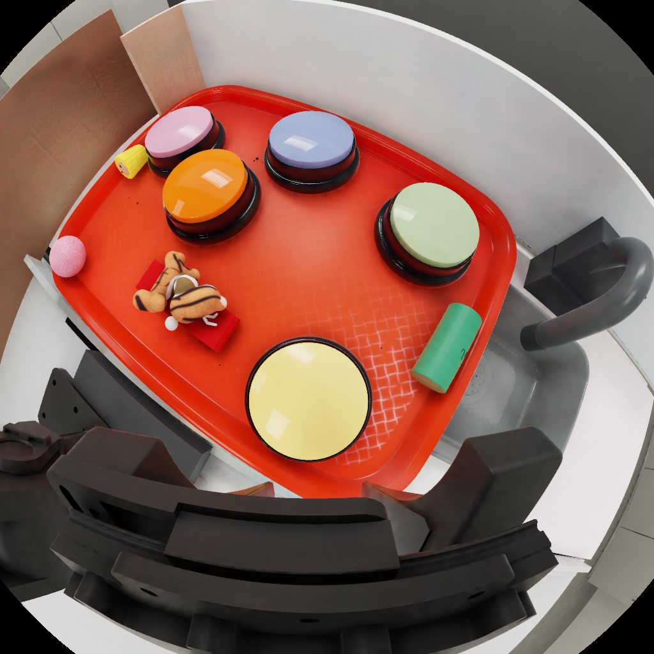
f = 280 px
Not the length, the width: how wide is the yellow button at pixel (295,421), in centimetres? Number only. 7.8
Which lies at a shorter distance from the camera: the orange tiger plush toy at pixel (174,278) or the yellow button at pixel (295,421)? yellow button
